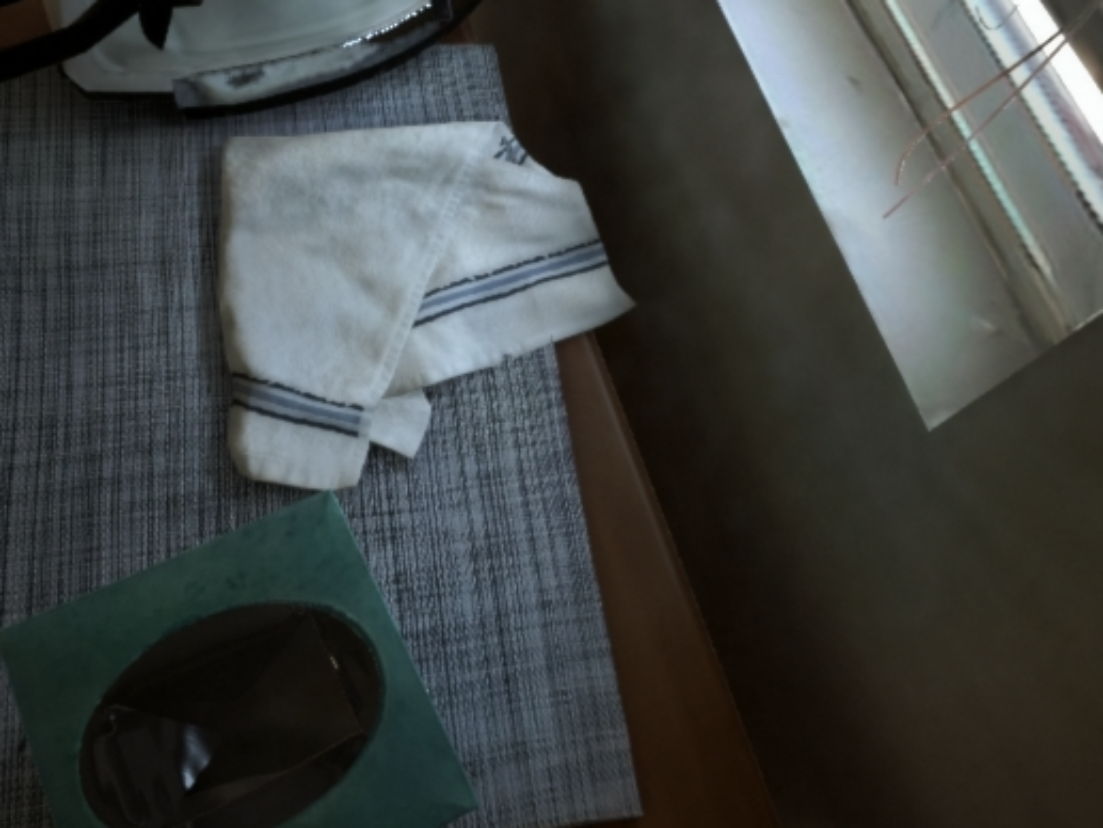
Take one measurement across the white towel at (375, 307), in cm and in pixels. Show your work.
Physical size ≈ 21.4 cm
Endpoints: (220, 318), (622, 290)
Size in the image = √((622 − 220)² + (318 − 290)²) = 403 px
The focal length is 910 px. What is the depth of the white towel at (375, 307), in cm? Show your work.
Depth = focal length × physical size ÷ size in the image = 910 × 21.4 ÷ 403 = 48.3 cm
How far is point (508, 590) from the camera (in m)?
0.431
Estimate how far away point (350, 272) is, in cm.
47.9
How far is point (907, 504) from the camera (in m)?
0.394
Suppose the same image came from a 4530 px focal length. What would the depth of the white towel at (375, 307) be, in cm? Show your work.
Depth = focal length × physical size ÷ size in the image = 4530 × 21.4 ÷ 403 = 240.6 cm
